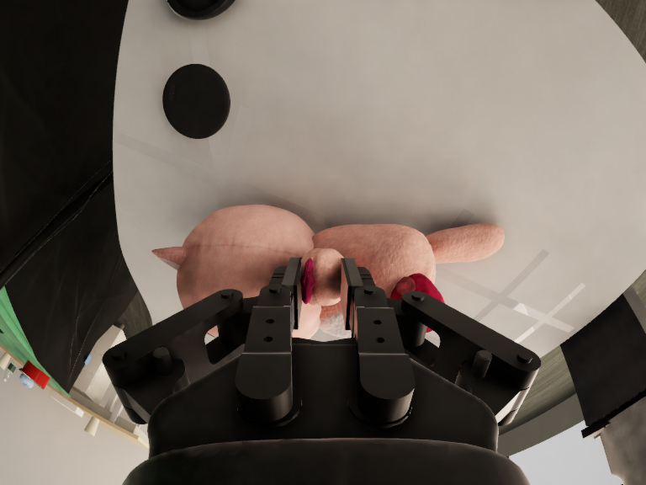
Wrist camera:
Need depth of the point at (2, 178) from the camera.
Around 276 millimeters
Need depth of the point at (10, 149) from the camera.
Around 273 millimeters
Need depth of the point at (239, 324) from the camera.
Around 106 millimeters
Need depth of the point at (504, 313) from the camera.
Around 277 millimeters
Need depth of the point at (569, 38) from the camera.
Around 117 millimeters
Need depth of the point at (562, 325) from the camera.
Around 282 millimeters
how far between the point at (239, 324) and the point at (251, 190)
Around 143 millimeters
